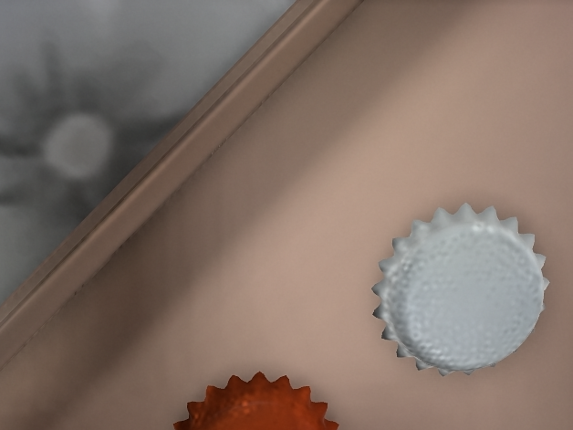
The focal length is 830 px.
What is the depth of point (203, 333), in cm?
14.4
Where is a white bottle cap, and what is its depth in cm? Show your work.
Pixel: (494, 281)
Edge pixels: (397, 344), (525, 233)
Apparent size = √((525 - 397)² + (344 - 233)²) = 169 px
Real size ≈ 2.9 cm
Depth = focal length · real size / apparent size = 830 · 2.9 / 169 = 14.2 cm
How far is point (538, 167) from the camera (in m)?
0.142
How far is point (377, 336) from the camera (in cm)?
14.6
